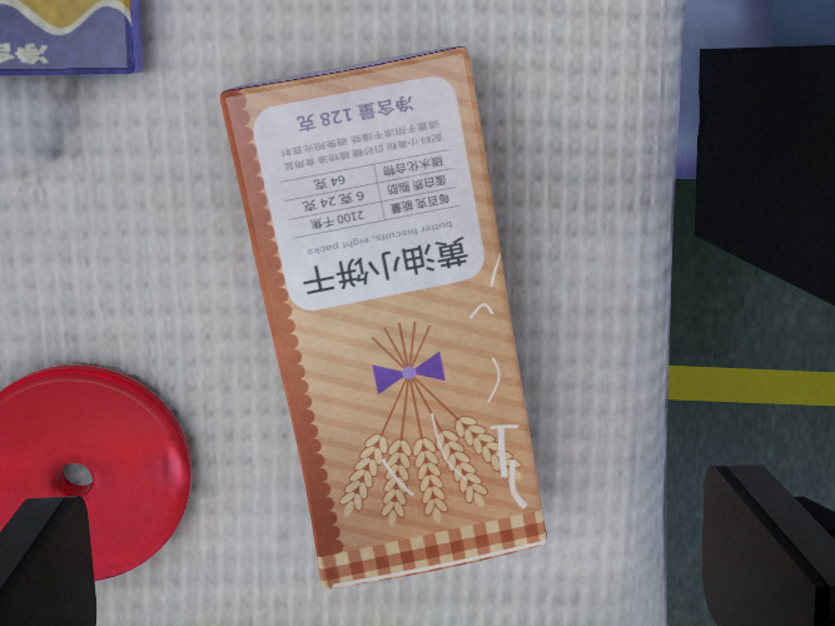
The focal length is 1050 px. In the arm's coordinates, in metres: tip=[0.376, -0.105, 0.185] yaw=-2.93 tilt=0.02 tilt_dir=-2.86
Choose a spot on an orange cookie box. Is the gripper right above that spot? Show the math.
Orange cookie box: pixel (342, 308)
Spot straight below the gripper: (366, 243)
Gap right in the picture ≈ -0.010 m
Gap up in the picture ≈ -0.023 m
Picture right, in the arm's axes = (cos(yaw), sin(yaw)) = (cos(-2.93), sin(-2.93)) = (-0.978, -0.210)
Picture up, in the arm's axes = (-sin(yaw), cos(yaw)) = (0.210, -0.978)
Move = gap right * picture right + gap up * picture up = -0.010 * (-0.978, -0.210) + (-0.023) * (0.210, -0.978) = (0.005, 0.025) m
New position = tip + move = (0.376, -0.105) + (0.005, 0.025) = (0.381, -0.080) m
Distance to move = sqrt(0.005^2 + 0.025^2) = 0.025 m
Lined up (within 0.02 m)? 0.025 >= 0.02, so no
